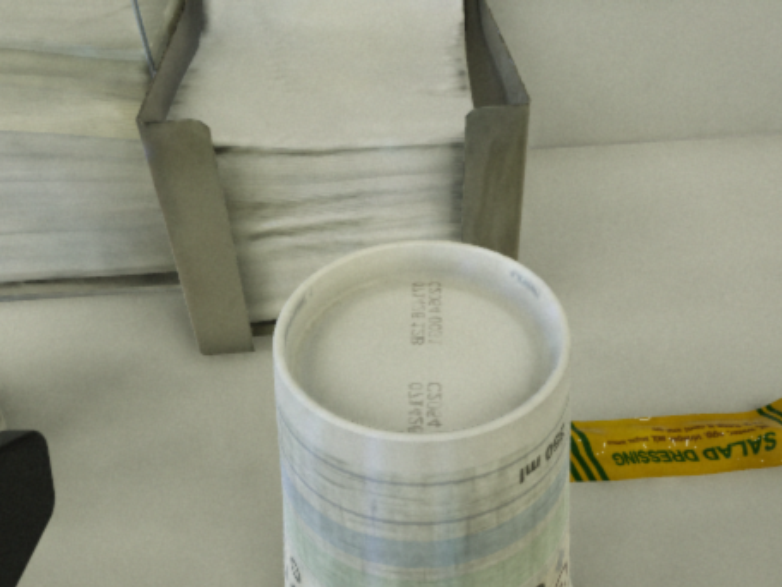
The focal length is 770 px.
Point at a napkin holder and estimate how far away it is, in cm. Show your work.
Pixel: (210, 306)
Edges: (165, 48), (237, 353)
Size in the image = √((237 − 165)² + (353 − 48)²) = 313 px
True size ≈ 12.9 cm
Depth = focal length × true size / size in the image = 770 × 12.9 / 313 = 31.7 cm
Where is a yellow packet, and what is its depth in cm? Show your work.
Pixel: (710, 455)
Edges: (687, 413), (694, 475)
Size in the image = √((694 − 687)² + (475 − 413)²) = 62 px
True size ≈ 2.5 cm
Depth = focal length × true size / size in the image = 770 × 2.5 / 62 = 31.0 cm
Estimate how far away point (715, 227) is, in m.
0.411
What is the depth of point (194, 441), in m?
0.301
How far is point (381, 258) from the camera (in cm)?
17.7
